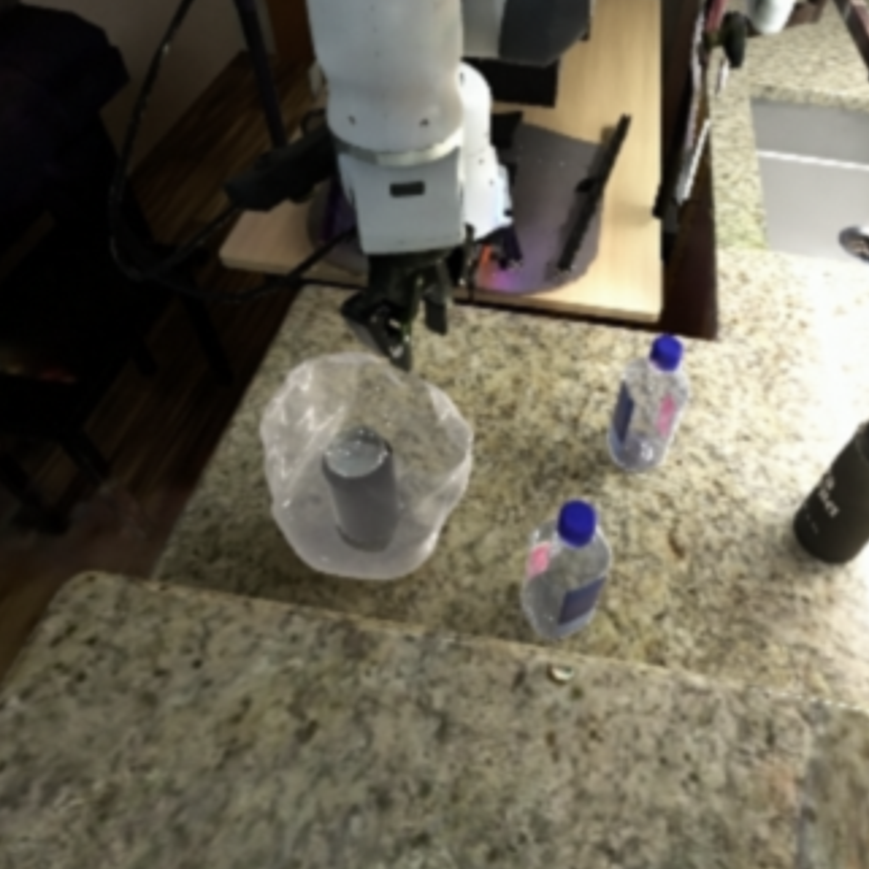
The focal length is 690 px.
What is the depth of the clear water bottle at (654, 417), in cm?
72.2
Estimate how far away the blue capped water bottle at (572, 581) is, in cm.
58.4
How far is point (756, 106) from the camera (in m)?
1.486
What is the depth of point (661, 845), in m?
0.450
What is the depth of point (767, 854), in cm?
45.0
